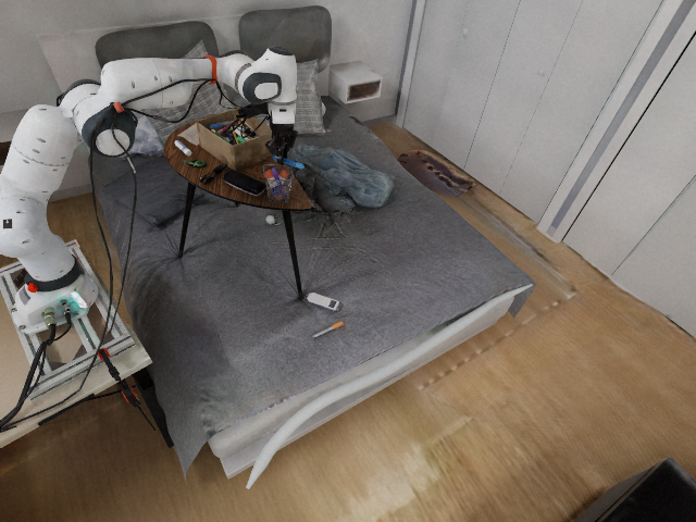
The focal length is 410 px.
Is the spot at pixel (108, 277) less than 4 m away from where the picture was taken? Yes.
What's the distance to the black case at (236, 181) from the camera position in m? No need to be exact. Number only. 1.4
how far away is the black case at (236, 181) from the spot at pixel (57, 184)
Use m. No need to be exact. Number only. 0.6
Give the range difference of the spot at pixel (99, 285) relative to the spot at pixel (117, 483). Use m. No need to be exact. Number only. -0.3
